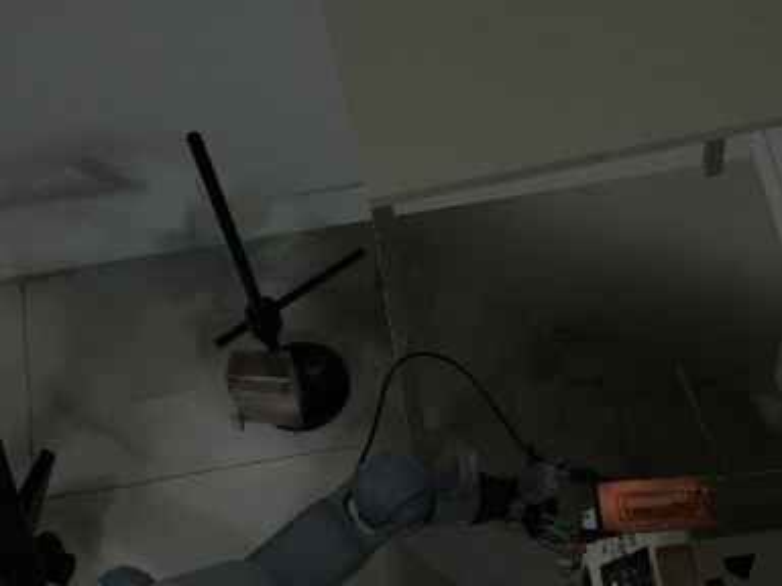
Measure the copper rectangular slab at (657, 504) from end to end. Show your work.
Real size ≈ 15.0 cm
Edge pixels: (594, 509), (710, 501)
Size in the image = √((710 − 594)² + (509 − 501)²) = 116 px
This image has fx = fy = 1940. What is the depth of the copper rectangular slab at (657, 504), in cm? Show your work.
Depth = focal length × real size / size in the image = 1940 × 15.0 / 116 = 250.9 cm
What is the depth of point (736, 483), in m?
2.557
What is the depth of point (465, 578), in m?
2.800
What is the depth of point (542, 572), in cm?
270.3
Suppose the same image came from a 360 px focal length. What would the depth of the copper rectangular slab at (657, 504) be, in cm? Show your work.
Depth = focal length × real size / size in the image = 360 × 15.0 / 116 = 46.6 cm
